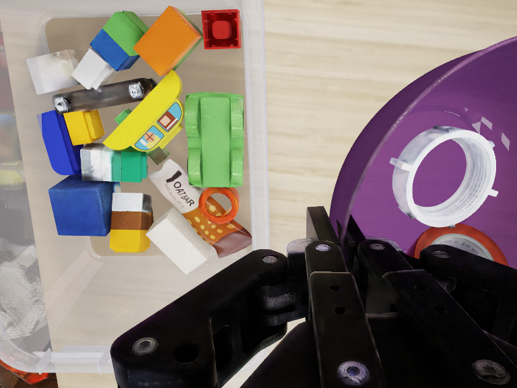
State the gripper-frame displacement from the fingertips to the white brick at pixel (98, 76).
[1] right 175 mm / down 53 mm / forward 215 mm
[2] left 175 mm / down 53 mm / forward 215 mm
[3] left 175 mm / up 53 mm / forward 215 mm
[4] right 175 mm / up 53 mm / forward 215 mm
3

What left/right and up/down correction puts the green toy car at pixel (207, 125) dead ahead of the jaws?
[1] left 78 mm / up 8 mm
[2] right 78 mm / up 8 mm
1

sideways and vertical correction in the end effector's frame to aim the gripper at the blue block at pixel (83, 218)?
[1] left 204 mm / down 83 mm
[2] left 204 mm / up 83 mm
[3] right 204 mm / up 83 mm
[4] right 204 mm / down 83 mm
1

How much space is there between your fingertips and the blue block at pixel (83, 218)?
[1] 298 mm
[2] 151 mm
1

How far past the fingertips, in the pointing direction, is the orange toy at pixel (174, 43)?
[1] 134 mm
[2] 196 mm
2

